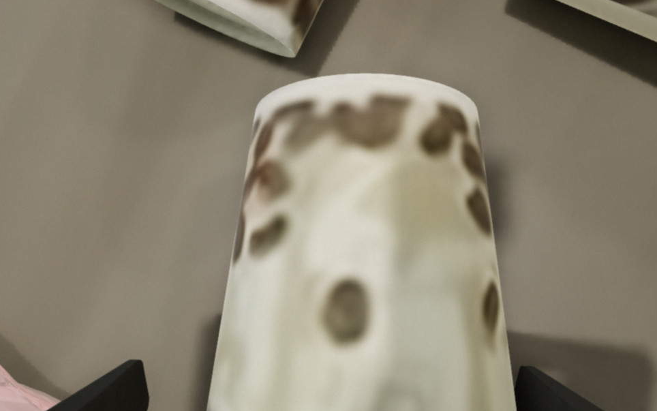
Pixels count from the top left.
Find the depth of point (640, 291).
4.8 in

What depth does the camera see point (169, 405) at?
5.7 in

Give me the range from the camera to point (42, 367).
6.0 in

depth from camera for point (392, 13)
5.4 in

